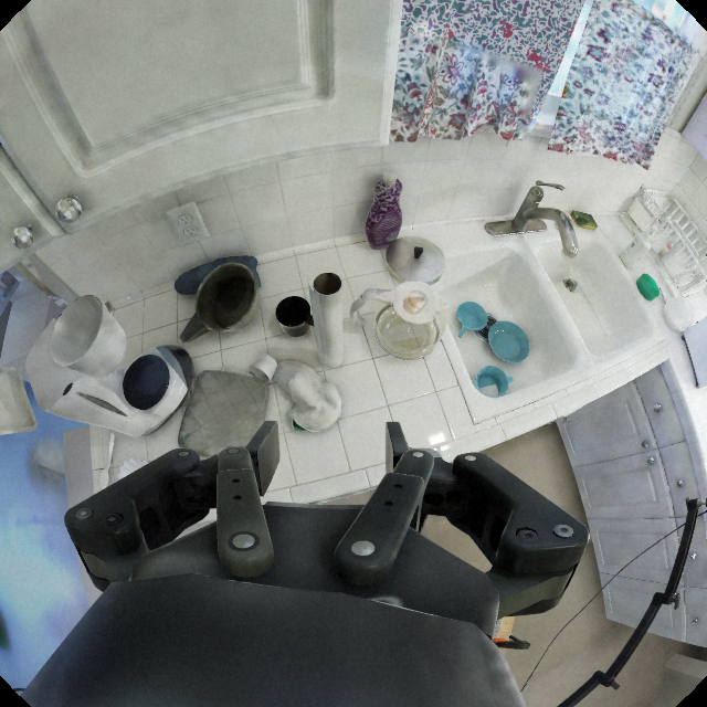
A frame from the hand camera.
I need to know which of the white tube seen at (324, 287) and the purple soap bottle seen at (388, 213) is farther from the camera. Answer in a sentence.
I think the purple soap bottle.
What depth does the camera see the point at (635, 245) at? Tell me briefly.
Looks like 808 mm.
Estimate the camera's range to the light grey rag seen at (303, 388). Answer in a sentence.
The light grey rag seen at (303, 388) sits about 652 mm away.
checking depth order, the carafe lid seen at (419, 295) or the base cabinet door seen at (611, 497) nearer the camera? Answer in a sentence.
The closer one is the carafe lid.
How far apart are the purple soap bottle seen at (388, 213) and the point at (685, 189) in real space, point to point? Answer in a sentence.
It's about 1489 mm.
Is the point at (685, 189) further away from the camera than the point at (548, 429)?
no
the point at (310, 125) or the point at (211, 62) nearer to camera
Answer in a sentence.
The nearer one is the point at (211, 62).
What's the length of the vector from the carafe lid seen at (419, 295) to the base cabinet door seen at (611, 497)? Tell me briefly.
roughly 1408 mm
